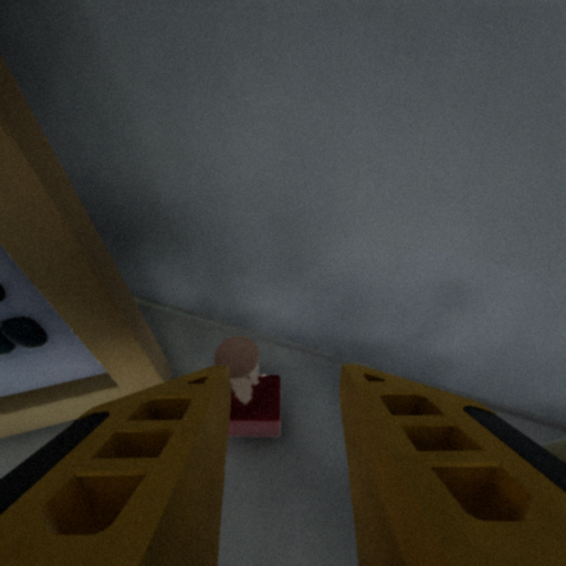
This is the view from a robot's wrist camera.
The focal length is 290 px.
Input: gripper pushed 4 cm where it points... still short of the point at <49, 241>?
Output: no
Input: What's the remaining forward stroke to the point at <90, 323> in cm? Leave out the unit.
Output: 2.9
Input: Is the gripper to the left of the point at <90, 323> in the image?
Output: no
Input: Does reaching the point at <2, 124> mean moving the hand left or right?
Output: left
